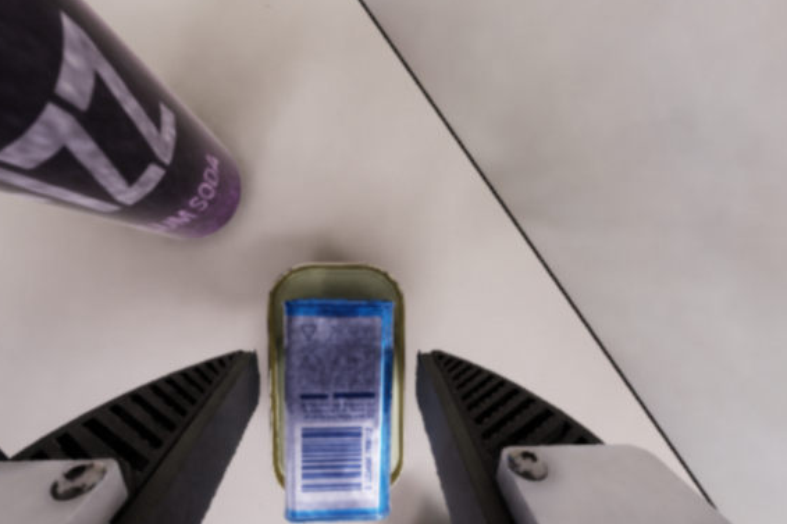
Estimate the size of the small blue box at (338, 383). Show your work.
Actual size: about 7.9 cm
Endpoints: (338, 300), (338, 522)
Size in the image = 522 - 300 = 222 px
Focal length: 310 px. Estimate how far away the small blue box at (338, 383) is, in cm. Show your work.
Depth = focal length * actual size / size in the image = 310 * 7.9 / 222 = 11.0 cm
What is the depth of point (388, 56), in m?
0.168
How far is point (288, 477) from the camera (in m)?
0.107
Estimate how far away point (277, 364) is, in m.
0.126
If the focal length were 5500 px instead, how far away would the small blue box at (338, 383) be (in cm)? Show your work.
Depth = focal length * actual size / size in the image = 5500 * 7.9 / 222 = 195.7 cm
